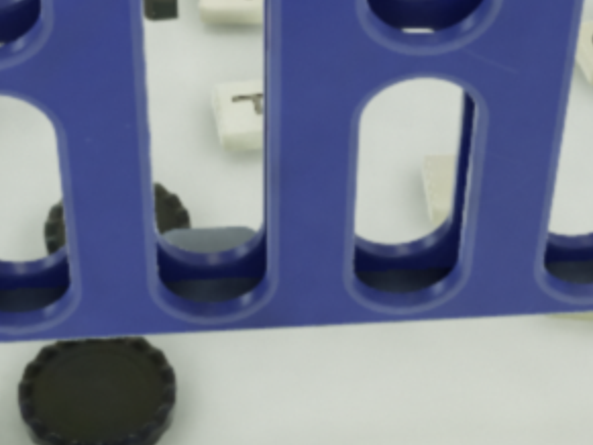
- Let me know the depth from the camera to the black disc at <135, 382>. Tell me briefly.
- Close to 15.8 inches.
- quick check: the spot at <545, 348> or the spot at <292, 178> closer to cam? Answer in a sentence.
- The spot at <292, 178> is in front.
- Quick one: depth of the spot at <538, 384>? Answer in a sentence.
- That's 16.1 inches.
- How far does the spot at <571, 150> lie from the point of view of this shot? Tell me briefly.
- Maybe 18.0 inches.
